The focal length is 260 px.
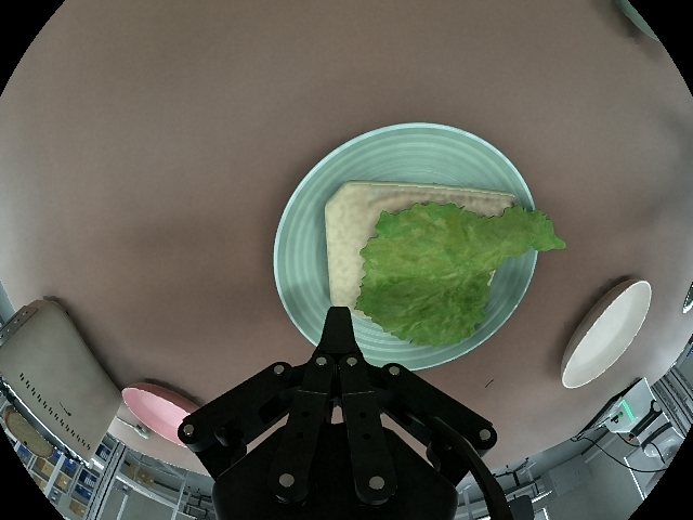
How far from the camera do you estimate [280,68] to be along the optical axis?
141 mm

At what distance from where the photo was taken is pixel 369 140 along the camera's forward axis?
0.140 meters

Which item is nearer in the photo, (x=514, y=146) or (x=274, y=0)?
(x=274, y=0)

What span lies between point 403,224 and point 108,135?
263mm

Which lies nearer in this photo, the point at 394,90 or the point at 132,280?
the point at 394,90

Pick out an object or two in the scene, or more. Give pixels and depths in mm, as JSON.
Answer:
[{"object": "green lettuce leaf", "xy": [453, 246], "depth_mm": 164}, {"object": "beige toaster", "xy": [76, 373], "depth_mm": 225}, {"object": "beige dish", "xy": [614, 312], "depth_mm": 239}, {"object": "bread slice", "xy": [358, 215], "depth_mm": 158}]

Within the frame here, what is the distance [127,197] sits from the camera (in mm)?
176

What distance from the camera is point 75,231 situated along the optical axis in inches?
7.39

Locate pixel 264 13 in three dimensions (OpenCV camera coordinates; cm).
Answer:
(-5.7, -17.0, 11.9)

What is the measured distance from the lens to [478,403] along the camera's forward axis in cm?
30.7

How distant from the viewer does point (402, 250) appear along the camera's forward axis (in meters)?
0.166

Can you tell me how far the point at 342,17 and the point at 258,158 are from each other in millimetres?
117

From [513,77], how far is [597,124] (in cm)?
10.8

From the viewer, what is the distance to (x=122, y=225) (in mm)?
188

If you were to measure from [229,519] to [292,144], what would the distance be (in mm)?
198

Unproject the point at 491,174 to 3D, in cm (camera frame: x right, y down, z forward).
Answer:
(9.9, -5.8, 15.6)

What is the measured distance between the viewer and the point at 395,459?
0.070 meters
